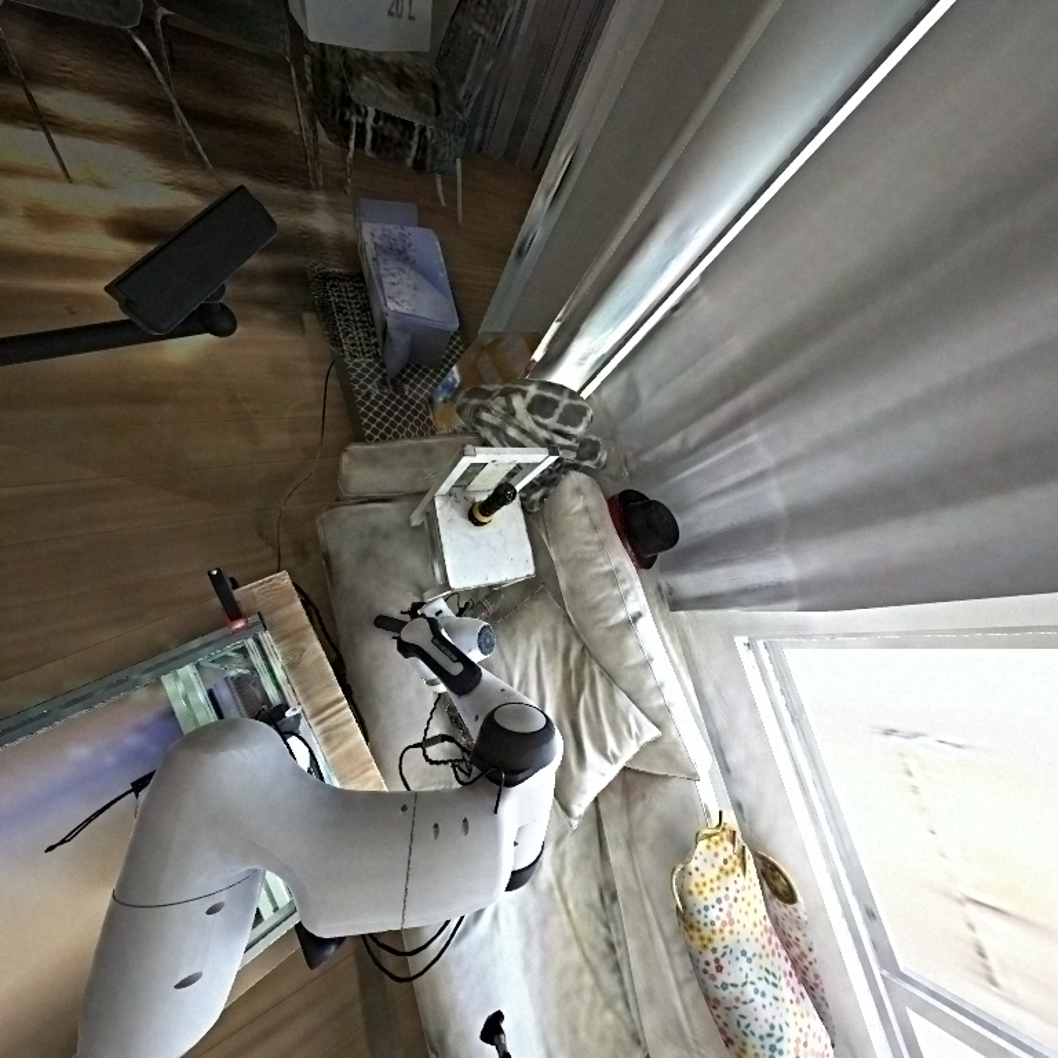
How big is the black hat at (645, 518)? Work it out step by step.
Physical span ~ 22.4 cm
Edge pixels: (631, 489), (662, 552)
Apparent span = sqrt((662 - 631)**2 + (552 - 489)**2) = 70 px
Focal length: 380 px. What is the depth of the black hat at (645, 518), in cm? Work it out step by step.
Distance from the camera = focal length * physical span / apparent span = 380 * 22.4 / 70 = 121.6 cm
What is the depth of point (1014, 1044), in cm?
79.8
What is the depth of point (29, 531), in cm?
118.1
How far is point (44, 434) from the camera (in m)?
1.259
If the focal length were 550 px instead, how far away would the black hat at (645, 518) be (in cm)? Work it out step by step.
Distance from the camera = focal length * physical span / apparent span = 550 * 22.4 / 70 = 176.0 cm
